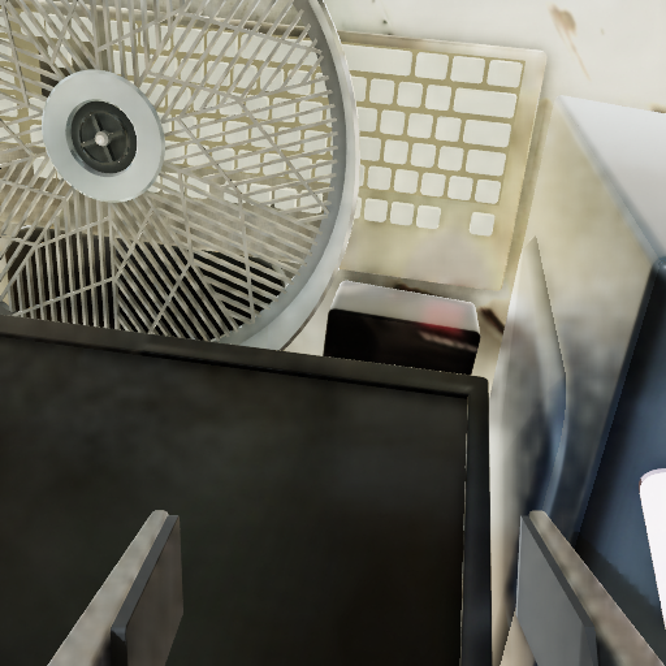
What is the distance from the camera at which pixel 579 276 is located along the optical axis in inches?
11.36

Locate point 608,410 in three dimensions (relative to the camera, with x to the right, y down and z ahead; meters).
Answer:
(0.079, 0.022, 0.214)

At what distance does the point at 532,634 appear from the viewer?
0.598ft

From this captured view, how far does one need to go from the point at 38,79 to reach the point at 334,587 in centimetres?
41.7

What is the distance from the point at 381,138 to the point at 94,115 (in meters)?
0.20

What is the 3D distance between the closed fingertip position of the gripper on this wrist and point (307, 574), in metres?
0.13

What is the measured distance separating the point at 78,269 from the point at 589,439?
0.47 m

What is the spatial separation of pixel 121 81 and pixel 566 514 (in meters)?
0.41

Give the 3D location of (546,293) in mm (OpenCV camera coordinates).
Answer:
(103, -19, 360)

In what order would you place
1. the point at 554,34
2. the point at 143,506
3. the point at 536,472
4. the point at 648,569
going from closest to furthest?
the point at 648,569, the point at 536,472, the point at 143,506, the point at 554,34

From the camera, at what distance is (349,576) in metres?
0.32

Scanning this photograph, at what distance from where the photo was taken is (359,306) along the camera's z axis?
518 millimetres

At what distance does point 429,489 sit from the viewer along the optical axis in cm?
36.0

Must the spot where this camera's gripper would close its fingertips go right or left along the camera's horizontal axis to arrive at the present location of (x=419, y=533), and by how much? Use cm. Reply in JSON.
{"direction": "right", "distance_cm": 3.5}

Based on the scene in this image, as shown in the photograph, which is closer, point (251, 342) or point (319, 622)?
point (319, 622)

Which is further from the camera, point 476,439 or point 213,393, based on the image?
point 213,393

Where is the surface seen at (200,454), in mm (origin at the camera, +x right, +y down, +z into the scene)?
(-66, 61, 375)

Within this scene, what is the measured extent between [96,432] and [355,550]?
0.15 metres

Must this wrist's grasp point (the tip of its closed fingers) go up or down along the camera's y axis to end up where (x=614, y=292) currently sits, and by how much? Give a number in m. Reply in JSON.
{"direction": "up", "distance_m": 0.074}

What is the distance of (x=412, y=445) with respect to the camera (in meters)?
0.39

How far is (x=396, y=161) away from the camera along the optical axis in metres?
0.51

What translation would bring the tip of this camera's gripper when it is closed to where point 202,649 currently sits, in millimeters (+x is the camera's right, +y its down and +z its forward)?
(-54, 59, 87)

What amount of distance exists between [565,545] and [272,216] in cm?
40.3

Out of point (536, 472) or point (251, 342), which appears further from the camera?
point (251, 342)

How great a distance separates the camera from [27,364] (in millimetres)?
433

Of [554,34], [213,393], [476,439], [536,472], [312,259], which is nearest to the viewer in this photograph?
[536,472]

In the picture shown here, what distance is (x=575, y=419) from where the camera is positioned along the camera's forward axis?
25.5 centimetres
